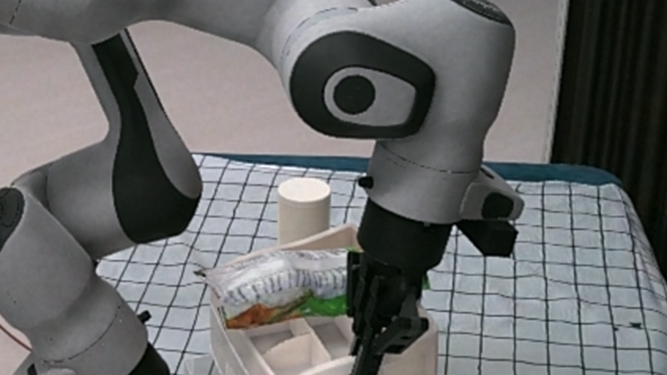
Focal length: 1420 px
### What's the straight distance from the surface at (182, 259) over to the snack bag at (287, 274) in centimeters? Just the number.
59

### If you stretched a string from the surface at (183, 216) straight to the surface at (95, 11), how long would it be in centimeters? Just the number.
22

### Is the snack bag at (287, 274) more than 200 cm from where the picture was taken?
No

